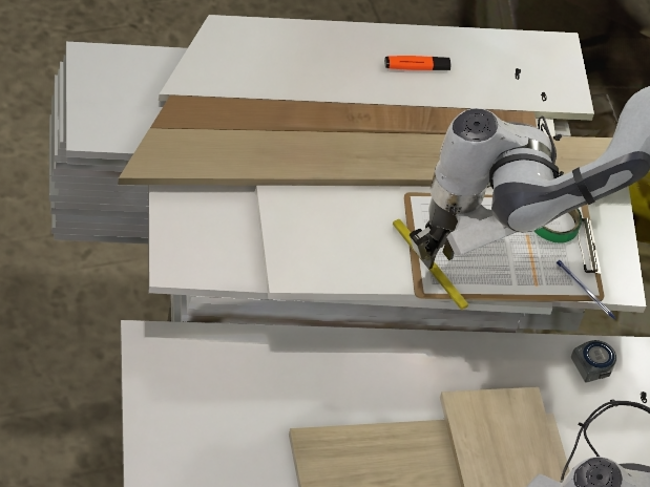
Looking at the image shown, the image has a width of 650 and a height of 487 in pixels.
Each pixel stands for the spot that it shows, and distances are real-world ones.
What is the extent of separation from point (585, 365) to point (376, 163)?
498 mm

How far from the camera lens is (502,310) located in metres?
4.53

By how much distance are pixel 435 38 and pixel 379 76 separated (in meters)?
0.15

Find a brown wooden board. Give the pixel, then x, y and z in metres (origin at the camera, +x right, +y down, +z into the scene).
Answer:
(321, 114), at (-0.005, -0.223, 4.681)

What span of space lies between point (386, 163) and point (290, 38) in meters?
0.32

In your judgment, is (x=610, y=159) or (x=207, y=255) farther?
(x=207, y=255)

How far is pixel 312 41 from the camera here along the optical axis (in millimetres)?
4791

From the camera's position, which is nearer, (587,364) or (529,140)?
(529,140)

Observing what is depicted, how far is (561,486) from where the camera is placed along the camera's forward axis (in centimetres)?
401.6

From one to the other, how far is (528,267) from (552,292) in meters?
0.06

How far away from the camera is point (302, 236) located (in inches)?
178.30

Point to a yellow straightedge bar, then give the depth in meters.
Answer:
(454, 291), 4.485 meters

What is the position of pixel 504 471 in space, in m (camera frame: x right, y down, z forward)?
(0.295, 0.375, 4.423)

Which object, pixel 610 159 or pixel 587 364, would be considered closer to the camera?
pixel 610 159

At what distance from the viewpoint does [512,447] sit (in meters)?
4.46

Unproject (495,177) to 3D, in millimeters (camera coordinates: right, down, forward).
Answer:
(268, -103, 4246)

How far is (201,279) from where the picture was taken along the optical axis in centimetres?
446.4

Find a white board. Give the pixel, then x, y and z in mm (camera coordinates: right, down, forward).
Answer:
(358, 244), at (57, 1, 4537)

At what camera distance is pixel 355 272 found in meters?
4.50

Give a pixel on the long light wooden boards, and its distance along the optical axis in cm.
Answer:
(296, 155), 461.4 cm

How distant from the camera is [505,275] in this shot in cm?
453.4
